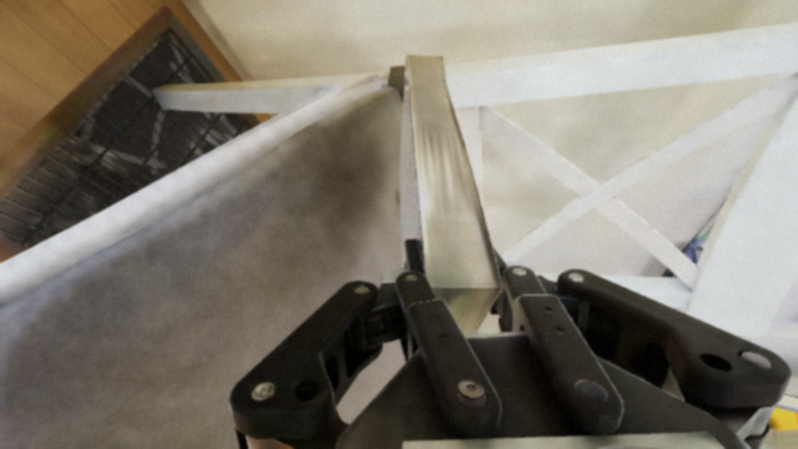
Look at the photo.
- From the wrist cam's point of view, where is the spot at (x=313, y=117) relative to the gripper's aim, horizontally and vertically, in mm? Use signs: + is right and down.
= [-83, -59]
- In which direction and by how much should the end effector translate sideways to align with the spot at (x=766, y=198), in mm? Count right as positive.
= +396
- How far past the fingertips, in the pointing direction, is the spot at (x=632, y=218), in mm?
= 255
- How far forward is the spot at (x=313, y=117), measured from the fingertips along where the gripper points, in mm?
= 128
- How far is the spot at (x=766, y=198) beyond where the jaws currently end, along the gripper axis, in mm?
= 192
